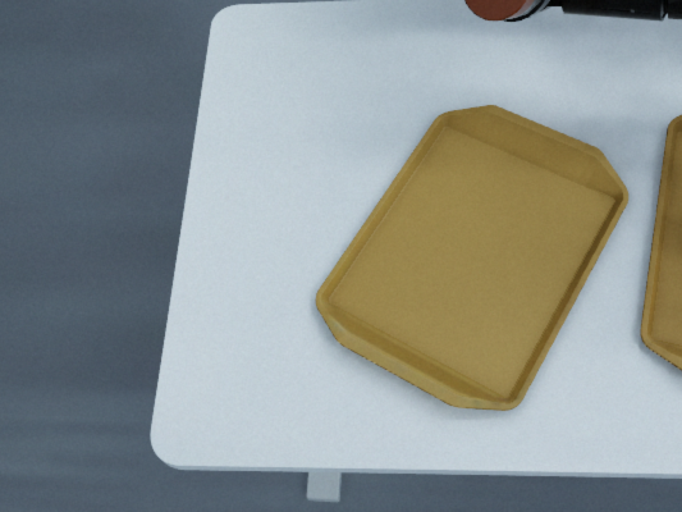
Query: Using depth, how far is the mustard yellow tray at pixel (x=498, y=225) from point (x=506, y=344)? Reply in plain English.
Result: Straight-line distance, the mustard yellow tray at pixel (x=498, y=225) to point (x=506, y=344): 18.3 cm.
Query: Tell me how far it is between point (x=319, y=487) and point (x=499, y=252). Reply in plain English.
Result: A string stretched from point (x=319, y=487) to point (x=499, y=252) would measure 78.6 cm.
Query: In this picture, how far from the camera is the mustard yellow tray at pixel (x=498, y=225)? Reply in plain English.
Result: The depth of the mustard yellow tray at pixel (x=498, y=225) is 114.0 cm.
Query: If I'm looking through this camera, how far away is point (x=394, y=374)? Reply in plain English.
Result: From where the picture was taken, point (x=394, y=374) is about 102.2 cm away.
